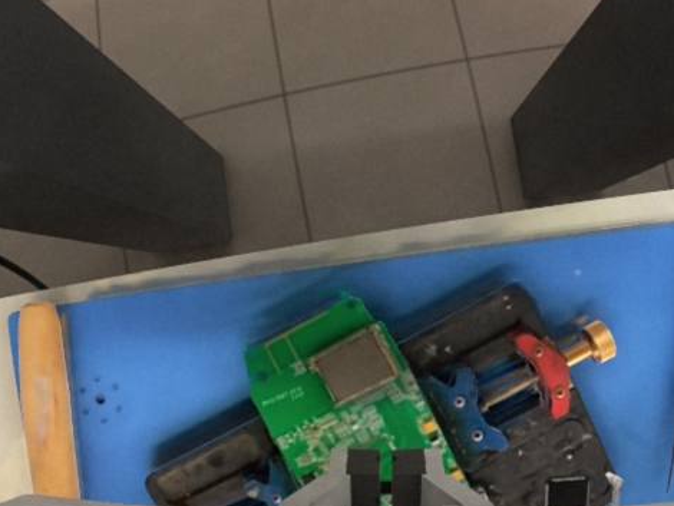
### What's the camera depth reading for the wooden handled brush at (x=48, y=357)? Round it.
I'd say 23 cm.

### Please determine how far apart the wooden handled brush at (x=48, y=357) and the black board holder at (x=471, y=346) are. Round it.
Around 16 cm, point to point.

### What distance separates the spot at (x=311, y=82) from the camera? Round it.
Approximately 107 cm.

### Looking at this photo, what's the depth of the black board holder at (x=471, y=346)? Round it.
It's about 23 cm away.

### How far are the spot at (x=311, y=82) and the spot at (x=538, y=301) from each other? Round it.
Somewhere around 89 cm.

### What's the camera's distance to the spot at (x=624, y=106)? Round it.
57 cm, roughly.

### At what distance from the camera does the spot at (x=651, y=298) appear? Round it.
About 24 cm from the camera.

